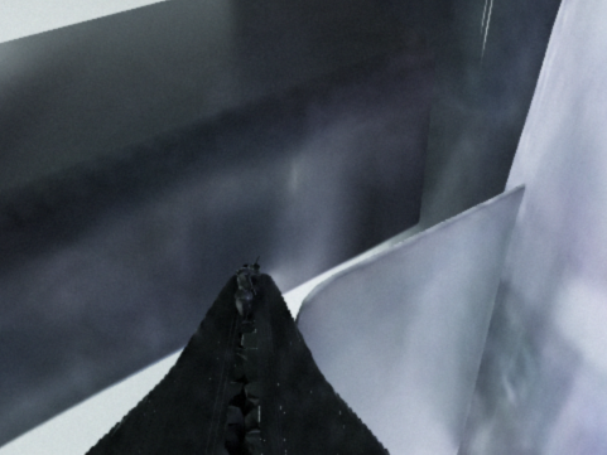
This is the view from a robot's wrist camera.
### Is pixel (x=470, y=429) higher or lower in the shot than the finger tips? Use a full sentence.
Pixel (x=470, y=429) is lower in the shot.

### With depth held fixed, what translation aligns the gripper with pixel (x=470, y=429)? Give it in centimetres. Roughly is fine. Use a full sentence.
Getting the TCP in line with pixel (x=470, y=429) takes 5 centimeters right and 5 centimeters down.

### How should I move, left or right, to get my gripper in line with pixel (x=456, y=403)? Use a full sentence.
To line up with pixel (x=456, y=403), the gripper must shift right.

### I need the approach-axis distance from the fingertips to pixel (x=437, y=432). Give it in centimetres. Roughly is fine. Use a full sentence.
Only counting the approach direction, pixel (x=437, y=432) is forward of the fingertip plane by 1 centimeter.

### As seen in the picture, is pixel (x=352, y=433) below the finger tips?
Yes.

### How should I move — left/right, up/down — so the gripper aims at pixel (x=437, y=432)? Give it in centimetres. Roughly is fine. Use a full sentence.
Depth aside, aligning with pixel (x=437, y=432) needs a move of 4 centimeters right and 5 centimeters down.

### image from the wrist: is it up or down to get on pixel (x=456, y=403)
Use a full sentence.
Seen from the hand camera, aiming at pixel (x=456, y=403) calls for a shift down.

